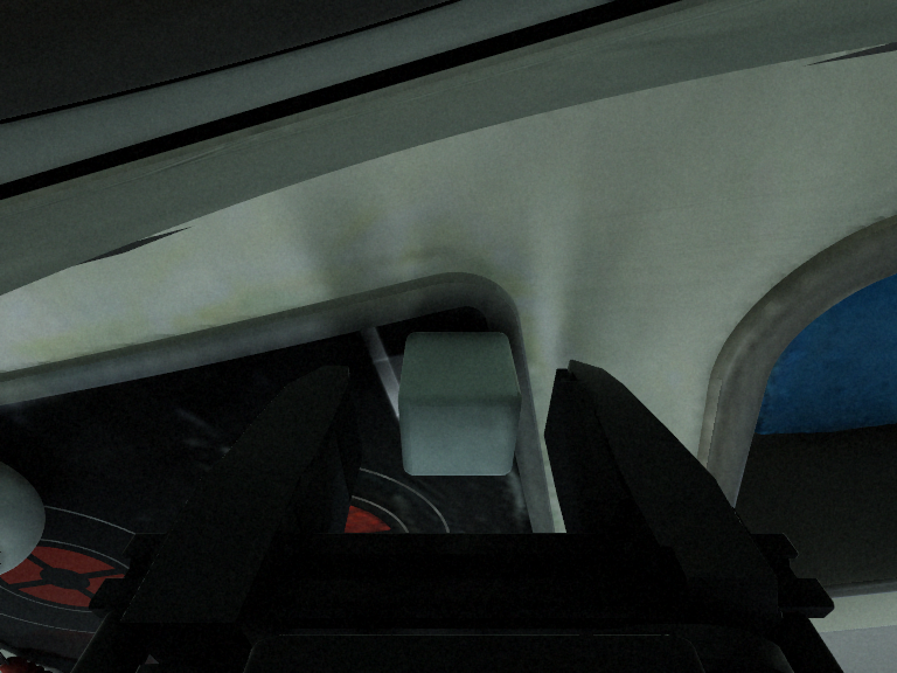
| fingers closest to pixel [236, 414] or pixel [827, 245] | pixel [236, 414] |
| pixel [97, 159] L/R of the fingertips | left |
